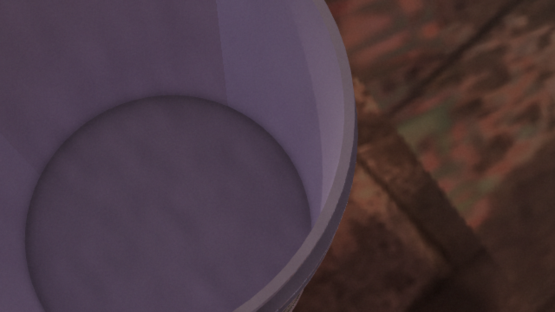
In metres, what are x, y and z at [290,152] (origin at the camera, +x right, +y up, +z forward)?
(0.010, 0.003, 1.078)

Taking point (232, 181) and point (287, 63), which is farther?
point (232, 181)

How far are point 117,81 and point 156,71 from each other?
3.3cm

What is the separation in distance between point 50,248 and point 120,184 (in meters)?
0.08

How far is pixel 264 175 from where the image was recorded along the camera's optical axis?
108.9 centimetres

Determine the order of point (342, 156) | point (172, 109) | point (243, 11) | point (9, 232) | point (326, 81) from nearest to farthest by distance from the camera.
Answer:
point (342, 156) < point (326, 81) < point (243, 11) < point (9, 232) < point (172, 109)

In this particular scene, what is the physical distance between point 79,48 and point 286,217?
225mm

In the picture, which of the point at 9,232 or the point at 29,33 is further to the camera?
the point at 9,232

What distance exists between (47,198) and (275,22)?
0.31 m

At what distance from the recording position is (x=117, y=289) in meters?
1.07

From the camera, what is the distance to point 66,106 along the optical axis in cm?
105.4

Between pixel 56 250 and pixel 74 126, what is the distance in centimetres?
10.4

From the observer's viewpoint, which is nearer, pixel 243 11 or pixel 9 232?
pixel 243 11

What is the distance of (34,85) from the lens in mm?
986

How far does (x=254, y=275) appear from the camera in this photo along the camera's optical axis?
1068 millimetres

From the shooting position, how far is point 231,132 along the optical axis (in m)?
1.10

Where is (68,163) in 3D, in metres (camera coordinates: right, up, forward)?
(-0.174, -0.006, 1.096)

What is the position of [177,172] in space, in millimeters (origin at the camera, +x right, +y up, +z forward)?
(-83, -13, 1092)

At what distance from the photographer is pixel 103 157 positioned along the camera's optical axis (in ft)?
3.60

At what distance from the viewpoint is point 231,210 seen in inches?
42.60

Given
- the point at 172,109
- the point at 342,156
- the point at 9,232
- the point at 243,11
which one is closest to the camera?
the point at 342,156

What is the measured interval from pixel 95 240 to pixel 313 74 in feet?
1.00

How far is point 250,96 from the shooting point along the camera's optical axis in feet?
3.45
